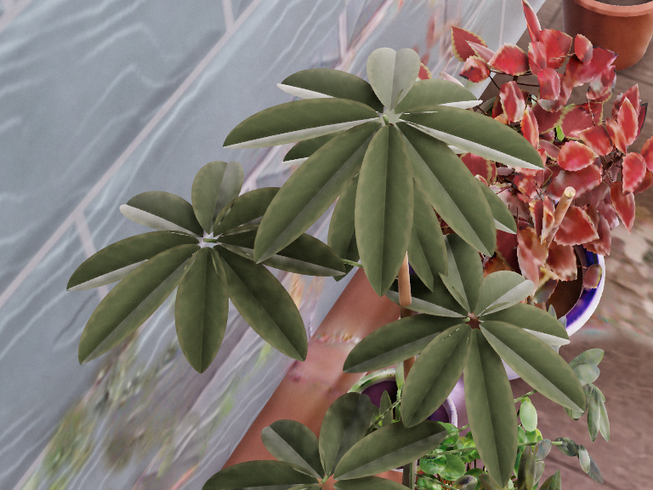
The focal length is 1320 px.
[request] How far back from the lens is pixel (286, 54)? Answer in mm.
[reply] 1229 mm
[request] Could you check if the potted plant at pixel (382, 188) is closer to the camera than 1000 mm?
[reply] yes
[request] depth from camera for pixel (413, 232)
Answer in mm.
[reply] 904 mm
